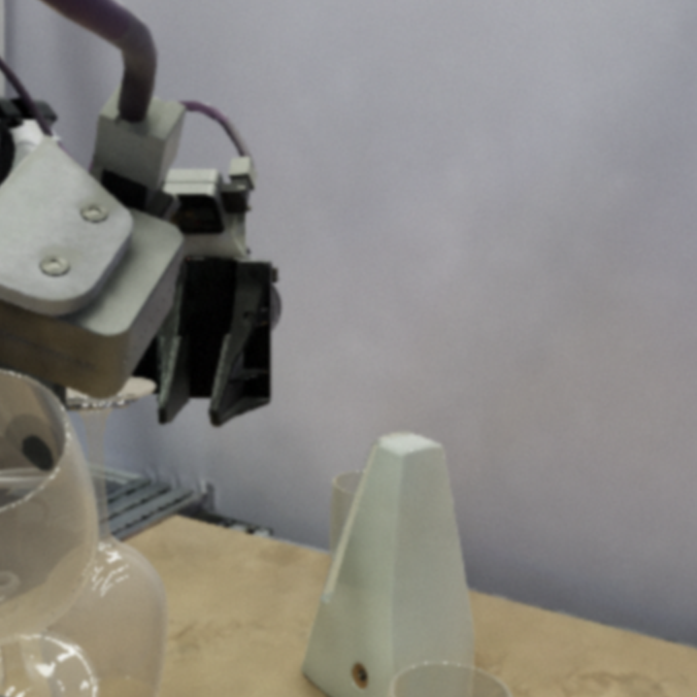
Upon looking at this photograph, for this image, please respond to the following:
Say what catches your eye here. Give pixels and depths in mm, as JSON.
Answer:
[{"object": "metronome", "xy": [388, 584], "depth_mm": 687}]

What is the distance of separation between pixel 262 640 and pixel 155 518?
0.912 feet

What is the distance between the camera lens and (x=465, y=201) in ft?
3.093

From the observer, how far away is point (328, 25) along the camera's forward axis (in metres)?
0.977

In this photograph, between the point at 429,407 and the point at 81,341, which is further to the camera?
the point at 429,407

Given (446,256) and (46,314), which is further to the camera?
(446,256)

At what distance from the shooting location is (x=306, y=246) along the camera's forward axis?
1028 millimetres

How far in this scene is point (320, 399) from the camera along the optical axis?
3.443 feet

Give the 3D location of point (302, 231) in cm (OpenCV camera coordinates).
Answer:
(-4.8, -11.9, 102.7)

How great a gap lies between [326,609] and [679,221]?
439 mm

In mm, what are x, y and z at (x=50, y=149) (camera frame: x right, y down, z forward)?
(-73, -49, 245)

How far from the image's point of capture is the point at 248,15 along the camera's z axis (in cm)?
101.5

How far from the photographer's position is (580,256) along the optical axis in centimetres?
90.2

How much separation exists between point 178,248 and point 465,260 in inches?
28.69

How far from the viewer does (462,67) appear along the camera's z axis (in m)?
0.923

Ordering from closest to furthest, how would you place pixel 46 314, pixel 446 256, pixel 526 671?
pixel 46 314 < pixel 526 671 < pixel 446 256

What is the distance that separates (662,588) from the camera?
915 mm

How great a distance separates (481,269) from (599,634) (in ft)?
1.125
